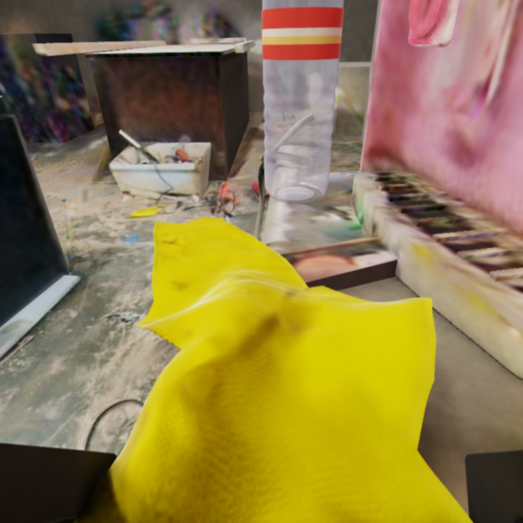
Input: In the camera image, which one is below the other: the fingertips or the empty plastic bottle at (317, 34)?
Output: the fingertips
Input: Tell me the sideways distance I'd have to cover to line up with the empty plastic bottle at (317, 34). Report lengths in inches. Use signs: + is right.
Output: +1.3
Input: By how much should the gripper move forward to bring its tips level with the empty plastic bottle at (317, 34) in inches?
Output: 6.0
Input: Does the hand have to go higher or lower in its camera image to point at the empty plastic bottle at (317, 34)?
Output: up
